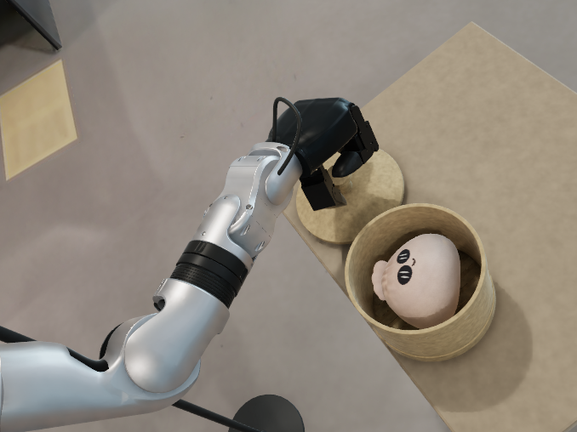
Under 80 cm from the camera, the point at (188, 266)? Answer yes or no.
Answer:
yes
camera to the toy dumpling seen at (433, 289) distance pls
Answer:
56.2 cm
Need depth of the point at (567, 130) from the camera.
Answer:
67.5 cm
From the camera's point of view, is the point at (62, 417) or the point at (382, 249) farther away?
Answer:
the point at (382, 249)
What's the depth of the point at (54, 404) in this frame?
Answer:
43.7 cm
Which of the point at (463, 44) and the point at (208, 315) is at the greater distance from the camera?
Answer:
the point at (463, 44)
